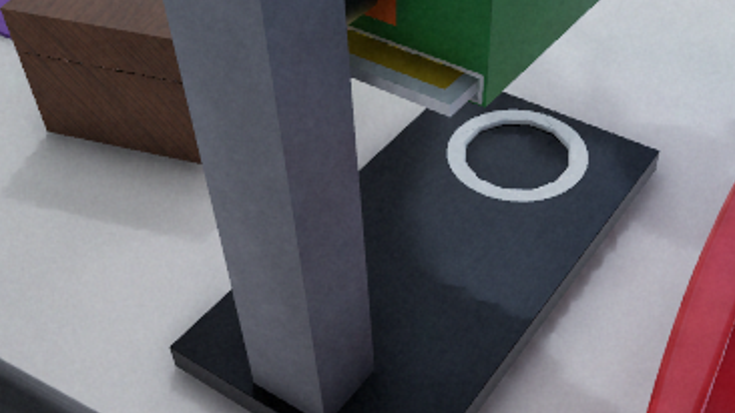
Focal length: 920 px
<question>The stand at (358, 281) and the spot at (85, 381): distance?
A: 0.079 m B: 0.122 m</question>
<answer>B</answer>
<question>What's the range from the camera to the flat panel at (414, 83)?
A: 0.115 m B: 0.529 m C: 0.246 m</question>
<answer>C</answer>
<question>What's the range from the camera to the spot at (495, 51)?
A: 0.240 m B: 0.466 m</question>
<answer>A</answer>
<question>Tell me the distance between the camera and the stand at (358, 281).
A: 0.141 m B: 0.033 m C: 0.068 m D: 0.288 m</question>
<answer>D</answer>
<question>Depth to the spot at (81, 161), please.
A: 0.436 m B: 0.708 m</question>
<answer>A</answer>
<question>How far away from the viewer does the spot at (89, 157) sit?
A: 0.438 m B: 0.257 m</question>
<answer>A</answer>
